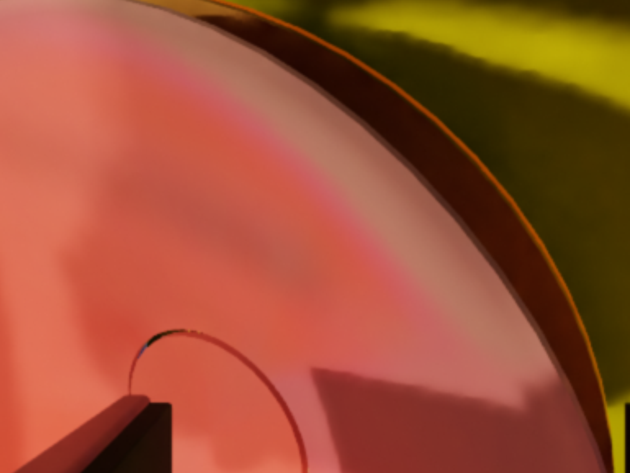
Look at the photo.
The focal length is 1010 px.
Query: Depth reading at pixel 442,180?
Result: About 16.6 centimeters.
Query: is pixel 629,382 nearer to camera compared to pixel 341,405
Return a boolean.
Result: False
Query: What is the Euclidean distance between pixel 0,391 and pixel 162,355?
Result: About 4.6 centimeters.
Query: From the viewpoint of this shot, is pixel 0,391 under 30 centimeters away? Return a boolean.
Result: True
